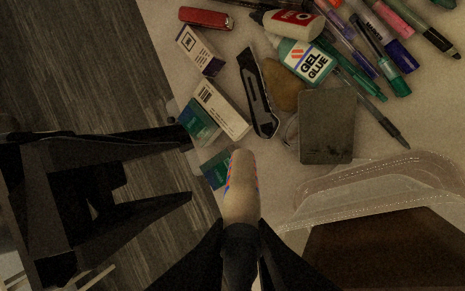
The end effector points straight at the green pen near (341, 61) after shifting 5.2 inches right and 3.9 inches up.
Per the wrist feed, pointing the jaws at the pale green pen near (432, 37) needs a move up.
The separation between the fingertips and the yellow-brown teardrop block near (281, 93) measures 8.8 inches.
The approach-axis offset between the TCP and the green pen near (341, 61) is 7.2 inches.
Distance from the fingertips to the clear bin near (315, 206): 6.3 inches.
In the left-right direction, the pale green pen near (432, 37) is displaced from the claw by 8.2 inches right.
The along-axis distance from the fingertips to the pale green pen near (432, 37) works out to 6.0 inches.
